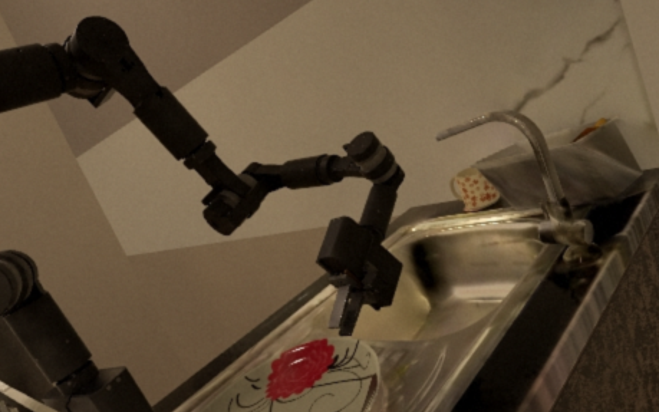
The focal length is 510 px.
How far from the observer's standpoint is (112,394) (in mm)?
529

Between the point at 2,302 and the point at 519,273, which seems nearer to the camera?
the point at 2,302

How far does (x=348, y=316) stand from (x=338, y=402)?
0.533 feet

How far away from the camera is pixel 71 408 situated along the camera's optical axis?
22.25 inches

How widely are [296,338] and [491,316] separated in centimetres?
35.2

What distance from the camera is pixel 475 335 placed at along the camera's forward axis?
2.179 ft

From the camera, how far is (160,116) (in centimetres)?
97.0

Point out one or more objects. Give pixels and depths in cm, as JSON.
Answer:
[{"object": "tap spout", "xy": [496, 115], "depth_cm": 71.9}, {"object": "metal tap", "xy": [583, 243], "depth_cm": 71.0}]

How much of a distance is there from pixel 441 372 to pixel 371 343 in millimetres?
160

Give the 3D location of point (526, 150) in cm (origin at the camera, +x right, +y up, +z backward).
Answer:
(42.2, 12.0, -107.3)

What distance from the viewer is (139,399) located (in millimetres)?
548

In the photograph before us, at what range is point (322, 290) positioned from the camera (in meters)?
1.037

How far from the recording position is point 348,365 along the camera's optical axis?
668 mm

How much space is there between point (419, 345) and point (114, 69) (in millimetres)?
728

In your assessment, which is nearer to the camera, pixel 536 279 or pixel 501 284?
pixel 536 279

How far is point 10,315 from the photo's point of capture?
536 mm

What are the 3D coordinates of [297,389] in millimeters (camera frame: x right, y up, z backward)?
(-42, -243, -676)

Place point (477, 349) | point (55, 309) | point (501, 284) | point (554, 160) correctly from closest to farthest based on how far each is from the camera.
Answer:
point (55, 309) → point (477, 349) → point (554, 160) → point (501, 284)
